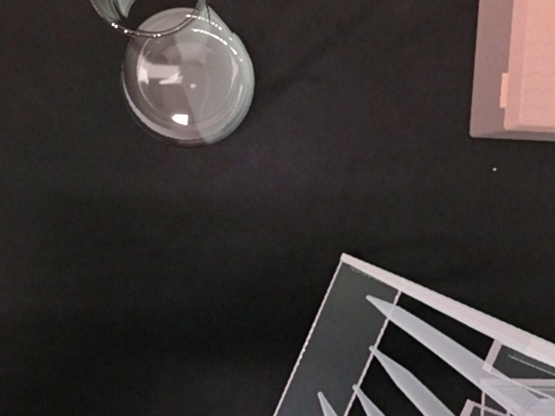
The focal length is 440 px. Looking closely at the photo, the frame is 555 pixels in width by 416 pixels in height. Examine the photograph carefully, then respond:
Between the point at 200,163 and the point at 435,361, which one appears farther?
the point at 435,361

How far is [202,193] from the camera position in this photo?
0.980 feet

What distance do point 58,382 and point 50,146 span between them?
162 millimetres

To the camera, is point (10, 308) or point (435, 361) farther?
point (435, 361)

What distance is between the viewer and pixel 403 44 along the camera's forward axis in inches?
12.28

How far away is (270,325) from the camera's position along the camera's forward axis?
30.5cm

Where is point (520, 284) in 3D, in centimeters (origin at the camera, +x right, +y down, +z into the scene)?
(17.1, 5.5, 32.5)

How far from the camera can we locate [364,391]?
0.314 meters

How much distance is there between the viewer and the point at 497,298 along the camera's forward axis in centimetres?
32.3

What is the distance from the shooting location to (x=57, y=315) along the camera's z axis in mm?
289

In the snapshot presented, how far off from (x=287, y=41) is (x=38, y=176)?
0.190 meters

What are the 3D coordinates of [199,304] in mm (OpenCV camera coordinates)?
(-54, 67, 300)

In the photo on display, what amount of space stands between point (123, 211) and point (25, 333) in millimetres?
108

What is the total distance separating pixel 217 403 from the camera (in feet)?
0.992

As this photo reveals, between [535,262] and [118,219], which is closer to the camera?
[118,219]

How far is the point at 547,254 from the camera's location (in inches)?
12.85

